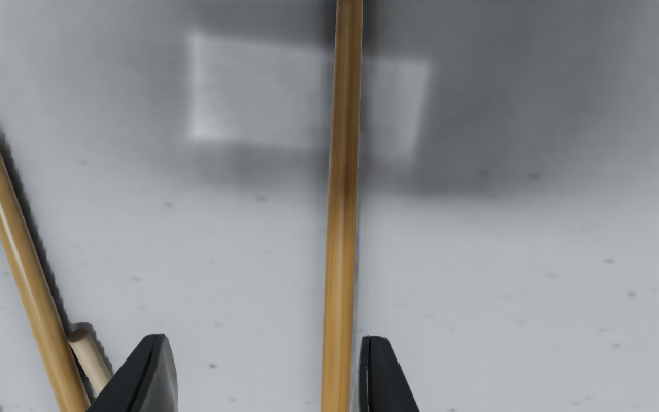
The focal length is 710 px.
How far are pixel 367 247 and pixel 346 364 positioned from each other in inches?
1.14

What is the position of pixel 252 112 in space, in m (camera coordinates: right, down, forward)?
(-0.014, -0.017, 0.128)

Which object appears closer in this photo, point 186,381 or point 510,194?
point 510,194

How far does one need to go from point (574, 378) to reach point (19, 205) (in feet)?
0.412

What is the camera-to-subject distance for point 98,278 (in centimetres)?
15.4

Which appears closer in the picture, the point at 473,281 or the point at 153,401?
the point at 153,401

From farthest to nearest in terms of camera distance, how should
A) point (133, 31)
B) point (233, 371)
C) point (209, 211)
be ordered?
point (233, 371)
point (209, 211)
point (133, 31)

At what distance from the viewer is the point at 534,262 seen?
0.143m

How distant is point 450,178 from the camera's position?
5.23 inches

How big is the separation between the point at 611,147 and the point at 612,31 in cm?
2.2

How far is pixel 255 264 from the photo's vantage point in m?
0.148

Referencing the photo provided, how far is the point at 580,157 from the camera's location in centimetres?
12.8

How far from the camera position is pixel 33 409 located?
182mm

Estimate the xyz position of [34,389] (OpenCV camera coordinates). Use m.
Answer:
(-0.074, 0.046, 0.177)

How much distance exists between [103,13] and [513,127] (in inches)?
2.89

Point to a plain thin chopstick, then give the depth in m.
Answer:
(94,375), 0.165 m

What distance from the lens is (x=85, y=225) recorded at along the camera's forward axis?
0.145 metres

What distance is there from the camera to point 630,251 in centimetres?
14.0
